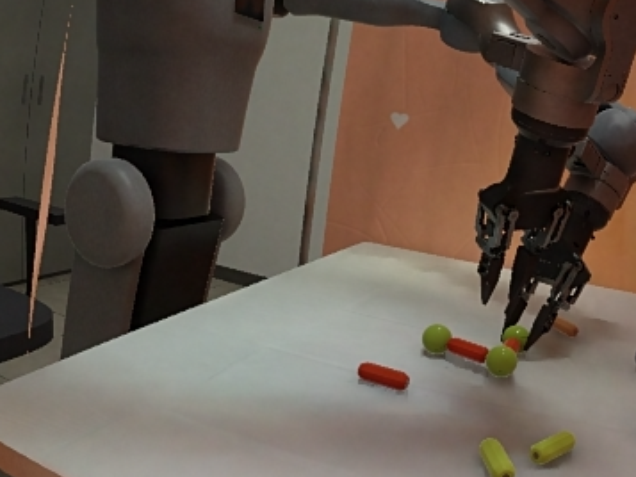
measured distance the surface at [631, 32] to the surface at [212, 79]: 0.536 meters.
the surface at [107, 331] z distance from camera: 0.858 meters.
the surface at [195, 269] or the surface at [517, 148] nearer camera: The surface at [517, 148].
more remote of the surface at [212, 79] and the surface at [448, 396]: The surface at [212, 79].
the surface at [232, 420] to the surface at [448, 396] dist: 0.214 meters.
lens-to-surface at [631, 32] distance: 0.415 meters.
